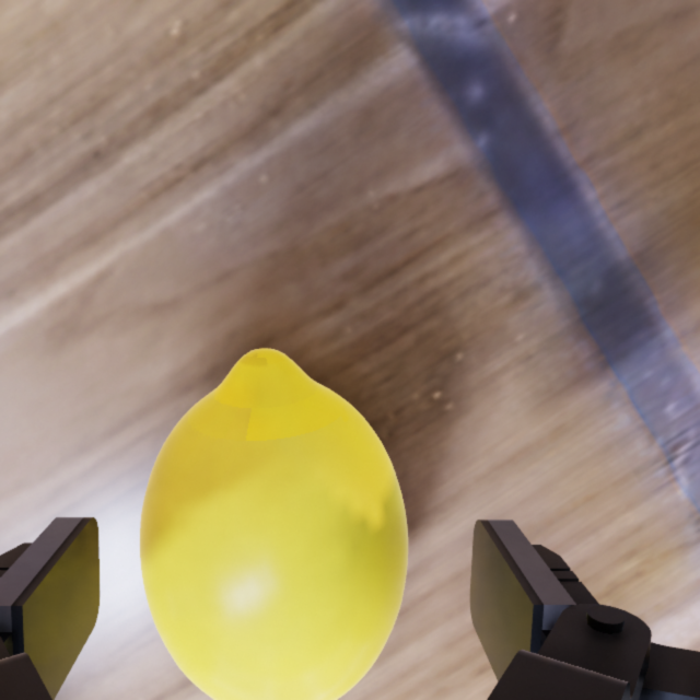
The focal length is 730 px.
Input: does the yellow lemon at x=246, y=579 sit closer to the lens than the point at x=170, y=98 does
Output: yes
Input: What's the distance from my viewpoint to the point at x=608, y=525 (millimeters)? Leave out the unit.
Output: 199
Input: Determine the distance from the point at x=608, y=525 to the point at x=61, y=76. Report lengths in millimeters. Leave out the unit.
Output: 181
Input: Quick check: how far is the point at x=170, y=98 from the yellow lemon at x=246, y=579 (millimeters)? Leave out the unit.
Output: 113
Input: Range to the point at x=548, y=336 (millimeters)? Leave out the unit.
Output: 189
Input: How far does the camera sit from the point at x=61, y=76 (millimeters)? Leave out the unit.
Output: 173
